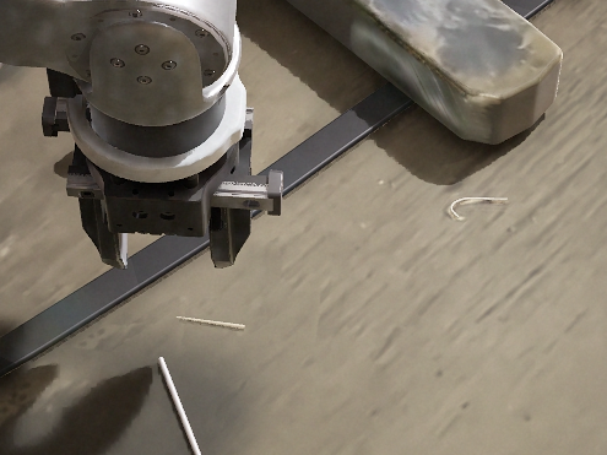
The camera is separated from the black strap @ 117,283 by 38 inches.
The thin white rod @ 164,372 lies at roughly 37 inches from the camera.
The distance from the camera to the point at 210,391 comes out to 37 inches.
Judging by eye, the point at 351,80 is 41 inches from the camera.
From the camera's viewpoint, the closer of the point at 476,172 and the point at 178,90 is the point at 178,90.
